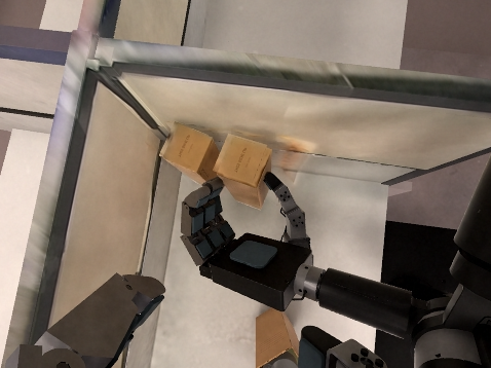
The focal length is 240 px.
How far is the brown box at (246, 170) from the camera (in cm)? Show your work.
True size: about 7.4 cm
Opposite edges: (216, 159), (263, 177)
Size in the image = sqrt((263 - 216)^2 + (177 - 159)^2) = 50 px
Depth = focal length * true size / size in the image = 240 * 7.4 / 50 = 35.5 cm
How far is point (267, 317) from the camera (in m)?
0.515
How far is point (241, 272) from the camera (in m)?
0.326
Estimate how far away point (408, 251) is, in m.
0.869
